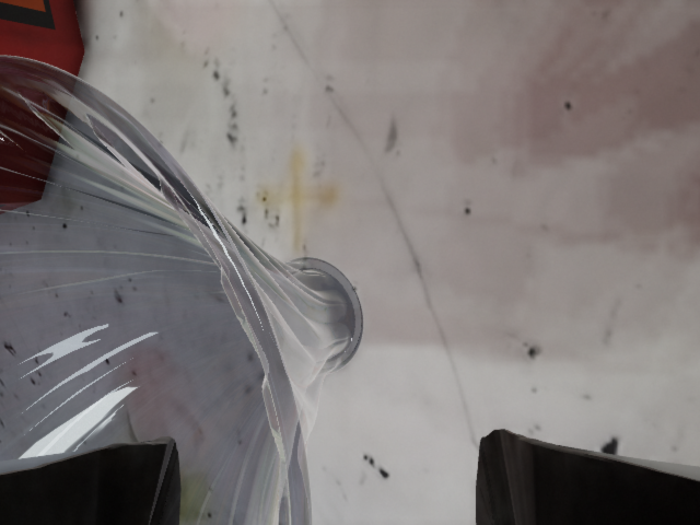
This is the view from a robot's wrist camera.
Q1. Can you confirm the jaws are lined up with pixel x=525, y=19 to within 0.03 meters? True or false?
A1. false

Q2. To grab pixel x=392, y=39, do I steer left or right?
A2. right

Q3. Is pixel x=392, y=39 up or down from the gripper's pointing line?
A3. up

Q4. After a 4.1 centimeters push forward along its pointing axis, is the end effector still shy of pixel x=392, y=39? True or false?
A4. true

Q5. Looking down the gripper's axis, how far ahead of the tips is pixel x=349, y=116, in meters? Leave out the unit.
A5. 0.075

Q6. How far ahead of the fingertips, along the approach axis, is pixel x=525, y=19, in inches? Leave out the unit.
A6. 2.1

